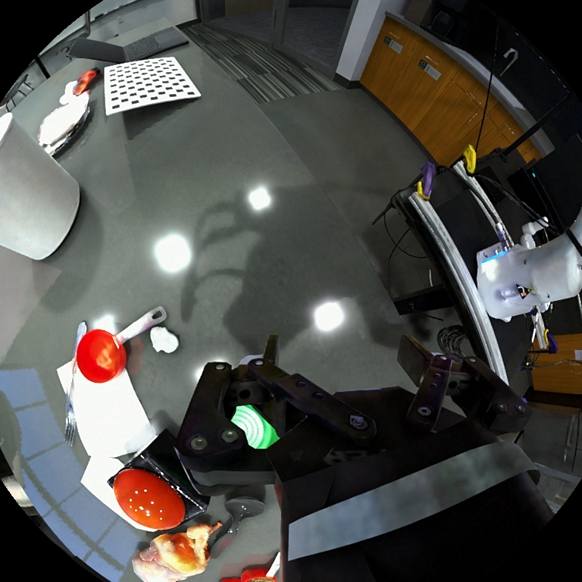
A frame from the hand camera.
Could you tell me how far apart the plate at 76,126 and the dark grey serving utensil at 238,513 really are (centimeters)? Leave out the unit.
82.1
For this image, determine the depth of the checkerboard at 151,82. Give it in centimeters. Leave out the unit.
31.8
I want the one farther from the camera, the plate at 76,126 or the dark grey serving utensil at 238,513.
plate
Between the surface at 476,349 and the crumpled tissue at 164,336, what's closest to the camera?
crumpled tissue at 164,336
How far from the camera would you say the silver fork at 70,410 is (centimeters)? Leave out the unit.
22.9
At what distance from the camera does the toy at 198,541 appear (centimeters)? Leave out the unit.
19.1
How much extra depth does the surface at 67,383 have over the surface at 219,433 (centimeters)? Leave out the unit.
16.6
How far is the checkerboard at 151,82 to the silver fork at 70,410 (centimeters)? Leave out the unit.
66.1
